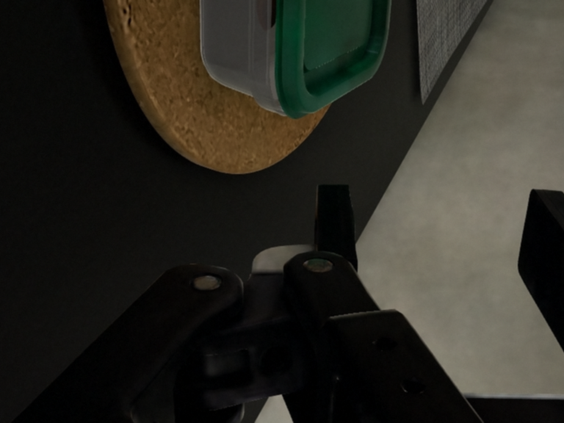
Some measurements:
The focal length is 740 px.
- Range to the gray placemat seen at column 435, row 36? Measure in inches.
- about 18.8 inches
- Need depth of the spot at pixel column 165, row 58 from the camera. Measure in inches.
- about 9.1 inches
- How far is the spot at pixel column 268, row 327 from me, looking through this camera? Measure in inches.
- about 4.7 inches
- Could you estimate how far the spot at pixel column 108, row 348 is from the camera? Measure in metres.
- about 0.102 metres
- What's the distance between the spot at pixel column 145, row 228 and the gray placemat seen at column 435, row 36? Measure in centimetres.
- about 28.8 centimetres
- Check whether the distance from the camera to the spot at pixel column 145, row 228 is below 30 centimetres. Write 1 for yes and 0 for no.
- 1
